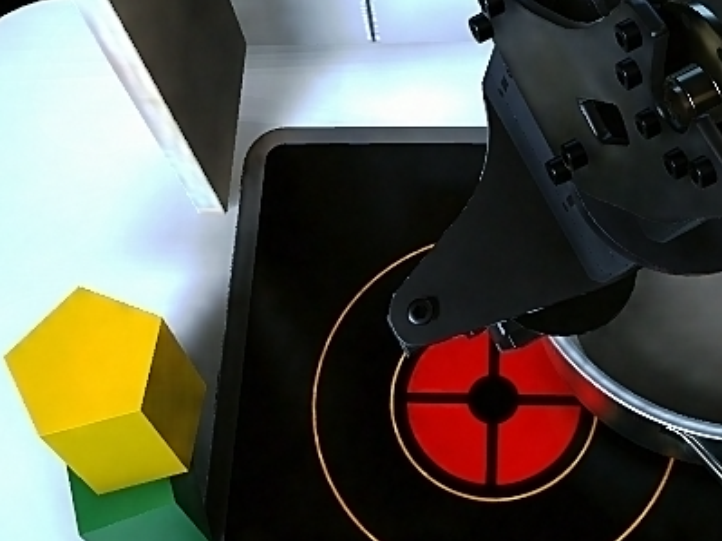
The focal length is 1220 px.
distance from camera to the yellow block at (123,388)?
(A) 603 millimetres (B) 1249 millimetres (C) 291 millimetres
(C) 291 millimetres

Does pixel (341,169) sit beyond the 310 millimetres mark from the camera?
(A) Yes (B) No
(A) Yes

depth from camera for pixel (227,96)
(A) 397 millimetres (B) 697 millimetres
(A) 397 millimetres

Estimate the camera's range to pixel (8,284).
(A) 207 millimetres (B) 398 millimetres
(B) 398 millimetres

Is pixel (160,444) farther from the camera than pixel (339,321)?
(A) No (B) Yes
(A) No

